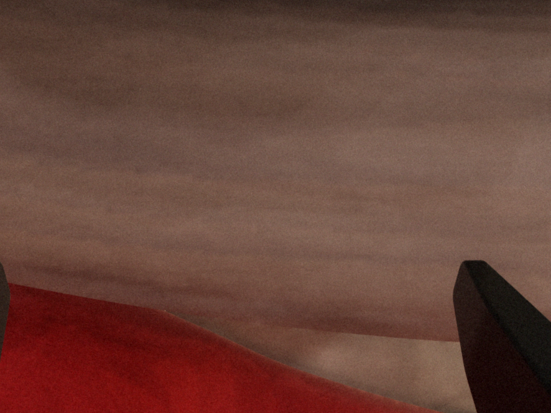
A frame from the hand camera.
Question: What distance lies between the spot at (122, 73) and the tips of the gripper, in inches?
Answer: The gap from the gripper tips to the spot at (122, 73) is around 4in.

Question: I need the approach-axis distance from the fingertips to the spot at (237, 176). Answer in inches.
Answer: The gripper's remaining advance to be level with the spot at (237, 176) is 3in.

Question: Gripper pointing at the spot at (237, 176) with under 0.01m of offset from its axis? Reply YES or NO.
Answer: NO.

